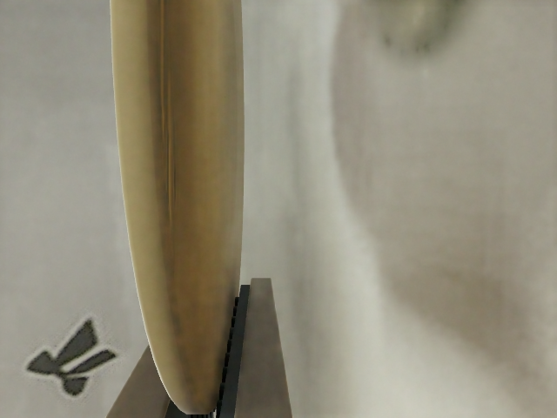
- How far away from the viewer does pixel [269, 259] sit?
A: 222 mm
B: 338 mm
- A
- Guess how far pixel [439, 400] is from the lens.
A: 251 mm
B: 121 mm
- B
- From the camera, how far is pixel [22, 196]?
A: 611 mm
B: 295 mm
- B
